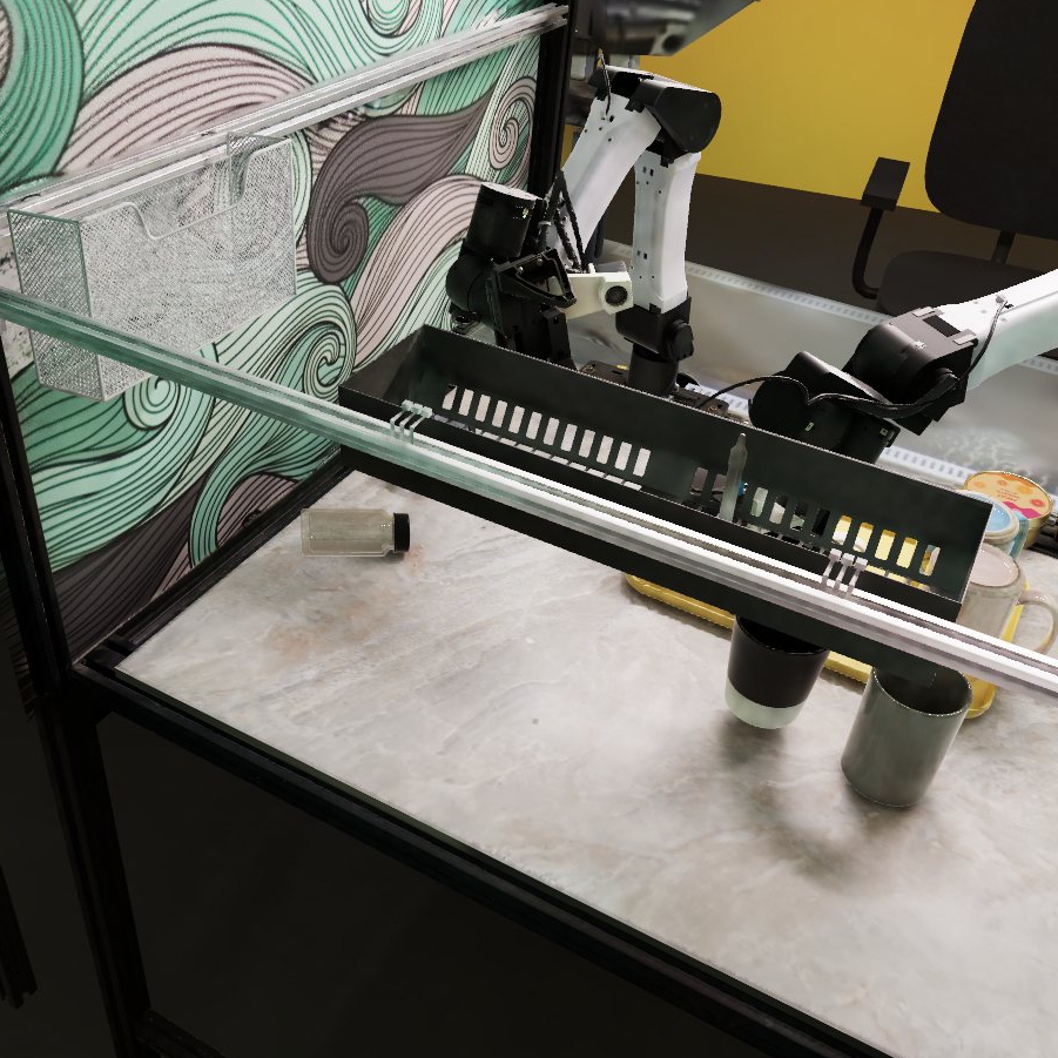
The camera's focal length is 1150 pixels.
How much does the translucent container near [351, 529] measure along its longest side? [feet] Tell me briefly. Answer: 0.3 ft or so.
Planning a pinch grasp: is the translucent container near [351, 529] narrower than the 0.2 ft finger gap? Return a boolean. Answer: true
